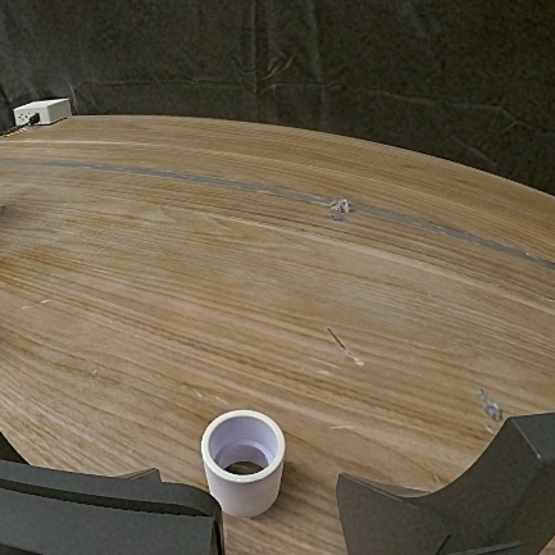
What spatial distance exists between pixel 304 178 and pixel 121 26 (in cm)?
52.1

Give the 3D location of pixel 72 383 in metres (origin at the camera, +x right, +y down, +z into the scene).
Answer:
(-0.124, 0.063, 0.212)

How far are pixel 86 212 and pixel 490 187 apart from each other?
1.719 feet

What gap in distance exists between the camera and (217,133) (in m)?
0.607

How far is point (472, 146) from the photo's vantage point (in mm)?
573

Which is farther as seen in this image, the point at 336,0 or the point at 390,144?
the point at 390,144

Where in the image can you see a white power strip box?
[49, 117]

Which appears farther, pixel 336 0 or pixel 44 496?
pixel 336 0

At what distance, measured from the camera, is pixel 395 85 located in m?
0.560

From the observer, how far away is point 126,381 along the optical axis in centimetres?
21.7

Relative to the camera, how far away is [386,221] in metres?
0.391

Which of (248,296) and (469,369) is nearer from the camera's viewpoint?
(469,369)

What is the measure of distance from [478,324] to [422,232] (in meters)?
0.131

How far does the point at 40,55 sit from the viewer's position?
27.27 inches

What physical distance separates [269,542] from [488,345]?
203mm

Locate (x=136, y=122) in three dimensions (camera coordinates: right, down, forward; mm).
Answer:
(-260, -302, 687)

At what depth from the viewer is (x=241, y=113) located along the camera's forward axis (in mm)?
667

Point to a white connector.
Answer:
[237, 441]

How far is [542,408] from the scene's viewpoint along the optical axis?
8.38 inches
